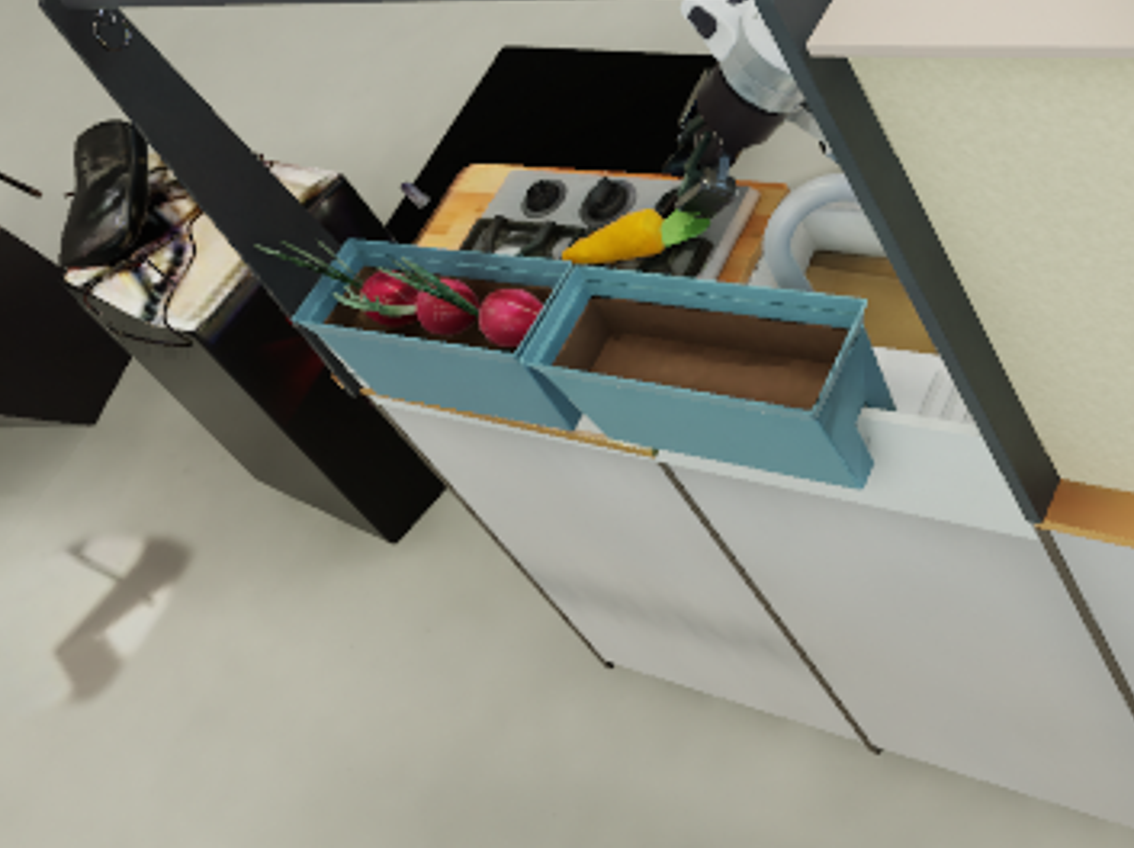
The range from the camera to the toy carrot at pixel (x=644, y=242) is one hundred forty-nine centimetres.
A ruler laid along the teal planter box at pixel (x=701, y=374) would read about twenty-eight centimetres.
